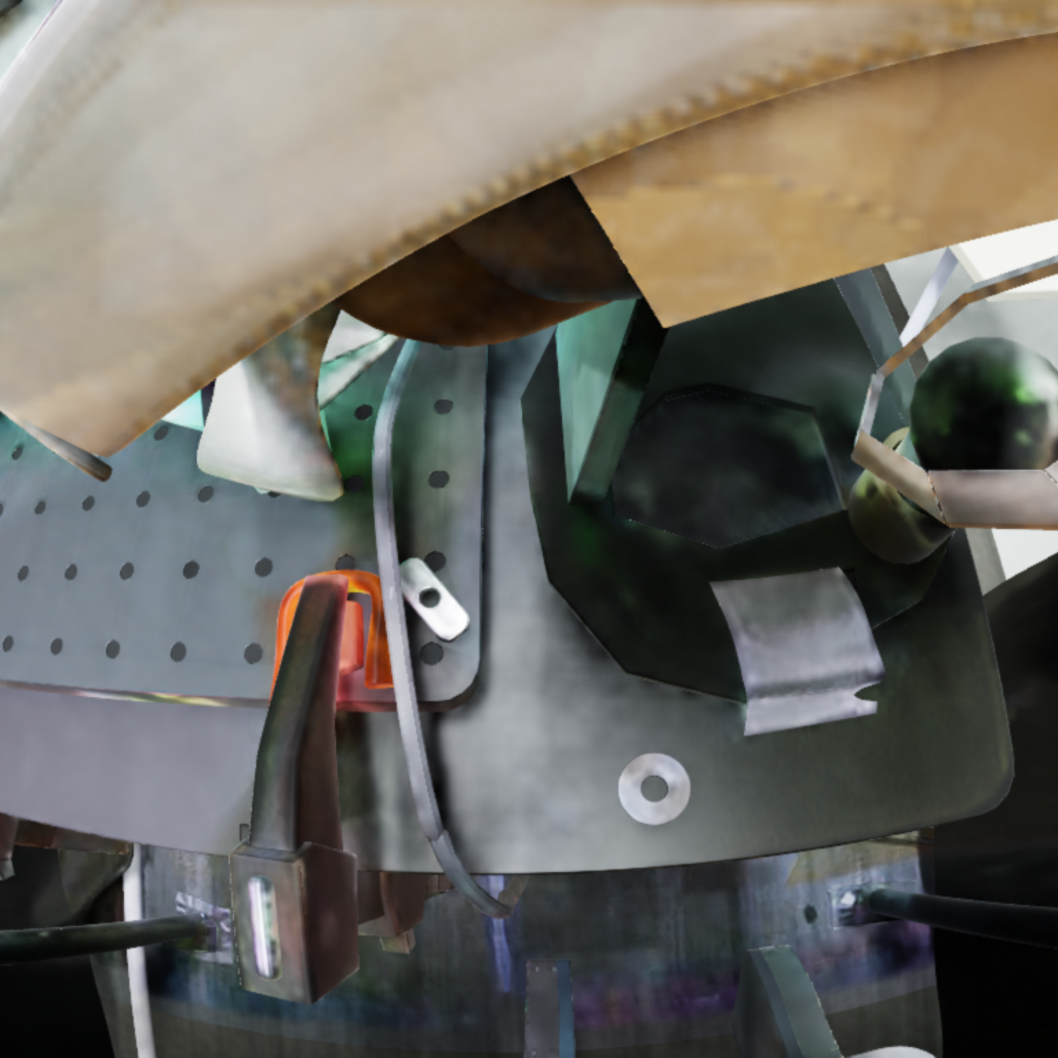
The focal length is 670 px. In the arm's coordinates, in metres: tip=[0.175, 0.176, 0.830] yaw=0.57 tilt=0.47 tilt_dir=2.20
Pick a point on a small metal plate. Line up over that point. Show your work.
Small metal plate: at (444, 619)
Where the gripper would land: (590, 841)
Error right in the image ~ -0.047 m
Error up in the image ~ 0.080 m
Image right, in the arm's axes = (cos(yaw), sin(yaw)) = (cos(0.57), sin(0.57)) = (0.842, 0.540)
Image up, in the arm's axes = (-sin(yaw), cos(yaw)) = (-0.540, 0.842)
Move = error right * image right + error up * image up = -0.047 * (0.842, 0.540) + 0.080 * (-0.540, 0.842) = (-0.083, 0.042) m
Goal = tip + move = (0.175, 0.176) + (-0.083, 0.042) = (0.092, 0.218) m
Length of the move = sqrt((-0.083)**2 + 0.042**2) = 0.093 m
Lined up before moving (within 0.02 m)? 0.093 >= 0.02, so no
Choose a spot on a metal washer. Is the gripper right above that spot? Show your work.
Metal washer: at (657, 766)
Where the gripper would land: (590, 841)
Error right in the image ~ 0.007 m
Error up in the image ~ 0.044 m
Image right, in the arm's axes = (cos(yaw), sin(yaw)) = (cos(0.57), sin(0.57)) = (0.842, 0.540)
Image up, in the arm's axes = (-sin(yaw), cos(yaw)) = (-0.540, 0.842)
Move = error right * image right + error up * image up = 0.007 * (0.842, 0.540) + 0.044 * (-0.540, 0.842) = (-0.018, 0.041) m
Goal = tip + move = (0.175, 0.176) + (-0.018, 0.041) = (0.157, 0.217) m
Length of the move = sqrt((-0.018)**2 + 0.041**2) = 0.045 m
Lined up (within 0.02 m)? 0.045 >= 0.02, so no
